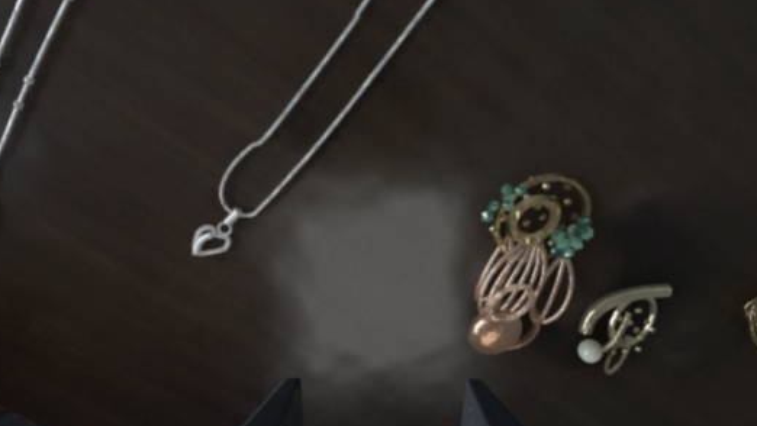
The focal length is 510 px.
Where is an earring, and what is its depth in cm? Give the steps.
Location: (569, 242)
Edges: (481, 216), (589, 216)
Apparent size = 589 − 481 = 108 px
Physical size ≈ 3.0 cm
Distance from the camera = focal length × physical size ÷ apparent size = 510 × 3.0 ÷ 108 = 14.2 cm
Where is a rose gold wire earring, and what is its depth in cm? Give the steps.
Location: (480, 289)
Edges: (481, 274), (572, 292)
Apparent size = √((572 − 481)² + (292 − 274)²) = 93 px
Physical size ≈ 2.9 cm
Distance from the camera = focal length × physical size ÷ apparent size = 510 × 2.9 ÷ 93 = 15.9 cm
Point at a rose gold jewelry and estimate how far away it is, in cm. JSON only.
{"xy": [480, 339], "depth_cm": 15.7}
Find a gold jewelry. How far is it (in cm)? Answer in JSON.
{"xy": [608, 302], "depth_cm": 15.8}
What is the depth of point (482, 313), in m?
0.157
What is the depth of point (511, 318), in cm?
15.4
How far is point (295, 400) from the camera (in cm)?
9.8
